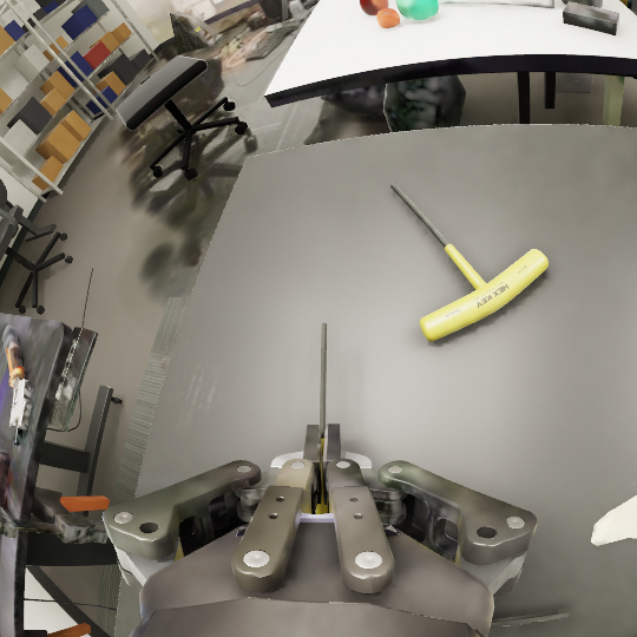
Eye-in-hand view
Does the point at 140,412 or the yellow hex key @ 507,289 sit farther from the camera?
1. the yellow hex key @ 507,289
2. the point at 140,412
2
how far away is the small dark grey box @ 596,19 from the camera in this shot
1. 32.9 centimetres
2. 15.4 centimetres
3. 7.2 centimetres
1
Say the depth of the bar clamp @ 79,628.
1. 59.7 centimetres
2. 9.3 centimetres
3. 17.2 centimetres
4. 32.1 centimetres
4
